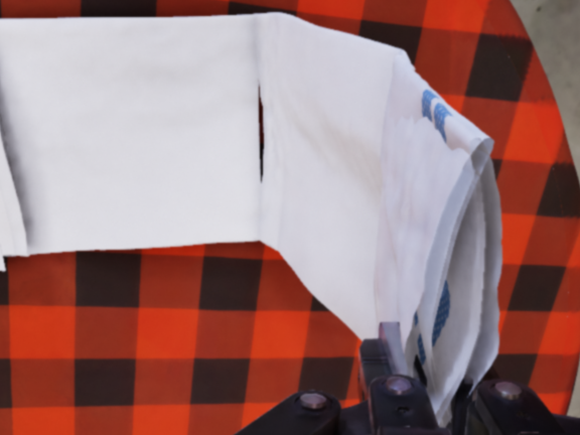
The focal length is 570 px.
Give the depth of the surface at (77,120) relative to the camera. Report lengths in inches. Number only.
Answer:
13
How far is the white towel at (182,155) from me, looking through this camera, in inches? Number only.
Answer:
14
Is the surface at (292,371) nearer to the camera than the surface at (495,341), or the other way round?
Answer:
surface at (495,341)
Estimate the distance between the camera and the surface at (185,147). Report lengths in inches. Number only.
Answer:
14
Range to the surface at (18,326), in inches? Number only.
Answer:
15
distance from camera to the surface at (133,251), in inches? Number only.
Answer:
15
